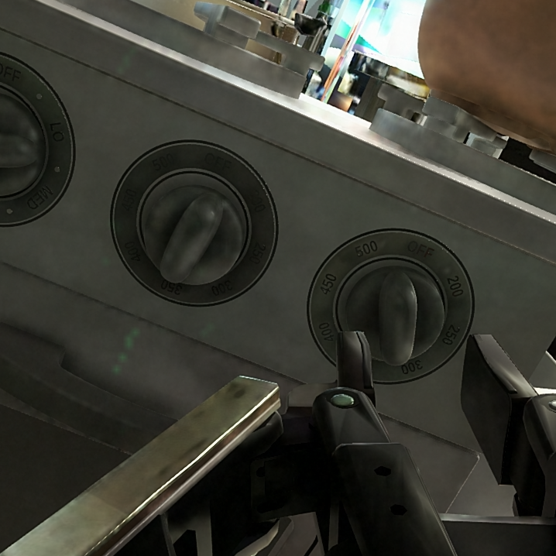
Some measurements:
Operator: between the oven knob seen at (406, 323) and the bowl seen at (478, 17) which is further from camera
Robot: bowl
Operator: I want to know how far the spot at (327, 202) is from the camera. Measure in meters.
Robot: 0.212
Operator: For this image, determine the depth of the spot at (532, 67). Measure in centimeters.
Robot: 25.6
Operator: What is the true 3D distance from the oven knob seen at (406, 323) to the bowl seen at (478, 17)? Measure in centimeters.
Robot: 14.5
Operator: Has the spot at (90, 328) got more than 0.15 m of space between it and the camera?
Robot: Yep.
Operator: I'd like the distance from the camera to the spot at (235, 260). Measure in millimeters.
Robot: 213
